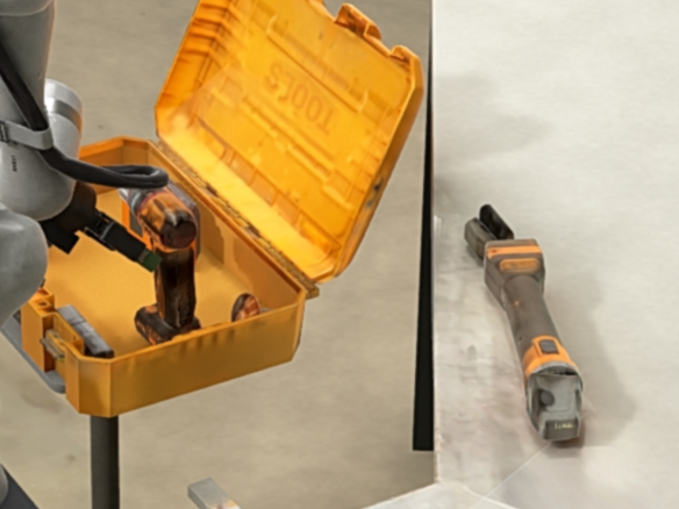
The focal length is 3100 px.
Prompt: Is the point at [347, 141] nearer to the point the photo was taken from than the point at [11, 249]? Write 1 for yes and 0 for no.
Response: 0

Prompt: what's the gap in depth from the point at [245, 69] to the point at [414, 385]
Report lengths in m. Tell me briefly.
Response: by 0.94 m

Prompt: Looking at this photo, what's the depth of the point at [120, 208] in m? Tell me briefly.
Response: 4.34 m, roughly.

